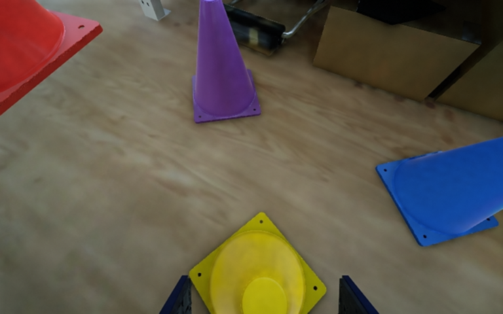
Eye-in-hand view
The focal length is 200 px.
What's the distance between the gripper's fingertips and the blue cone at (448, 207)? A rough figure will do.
28 cm
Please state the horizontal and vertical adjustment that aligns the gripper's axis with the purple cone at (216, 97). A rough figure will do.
left: 7 cm / up: 17 cm
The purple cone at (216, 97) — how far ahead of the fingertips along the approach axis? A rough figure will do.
25 cm
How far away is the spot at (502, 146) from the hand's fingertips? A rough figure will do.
28 cm
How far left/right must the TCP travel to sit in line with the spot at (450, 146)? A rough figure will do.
right: 35 cm
